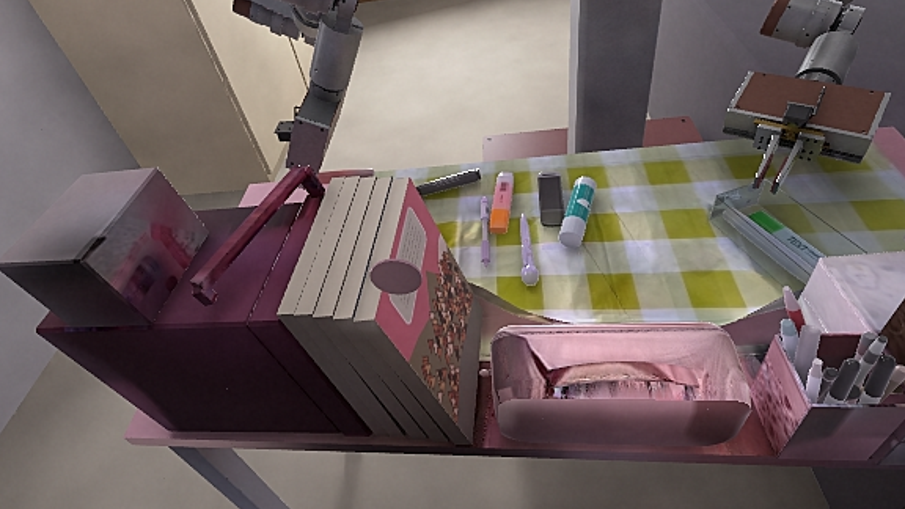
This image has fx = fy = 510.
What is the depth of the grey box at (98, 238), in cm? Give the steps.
Actual size ≈ 12.8 cm
Opposite edges: (57, 199), (165, 301)
Size in the image = √((165 - 57)² + (301 - 199)²) = 149 px
Distance from the camera = focal length · actual size / size in the image = 510 · 12.8 / 149 = 43.8 cm
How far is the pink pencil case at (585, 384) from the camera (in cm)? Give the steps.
Actual size ≈ 20.6 cm
Opposite edges: (491, 384), (747, 384)
Size in the image = 747 - 491 = 256 px
Distance from the camera = focal length · actual size / size in the image = 510 · 20.6 / 256 = 41.0 cm
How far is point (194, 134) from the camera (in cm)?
195.2
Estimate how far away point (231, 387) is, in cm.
48.9
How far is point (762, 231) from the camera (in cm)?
60.7
